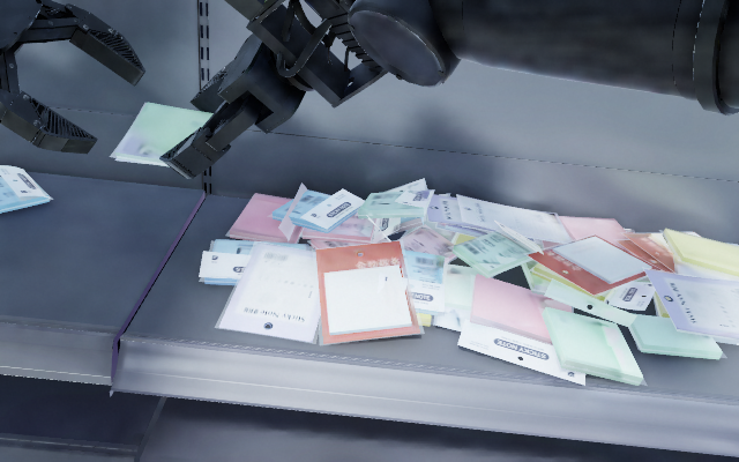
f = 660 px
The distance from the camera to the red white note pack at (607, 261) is 28.3 in.
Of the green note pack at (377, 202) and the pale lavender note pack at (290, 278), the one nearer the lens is the pale lavender note pack.
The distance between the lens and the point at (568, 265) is 27.7 in.
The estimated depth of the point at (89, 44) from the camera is 25.6 in.
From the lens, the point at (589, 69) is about 13.0 in away.
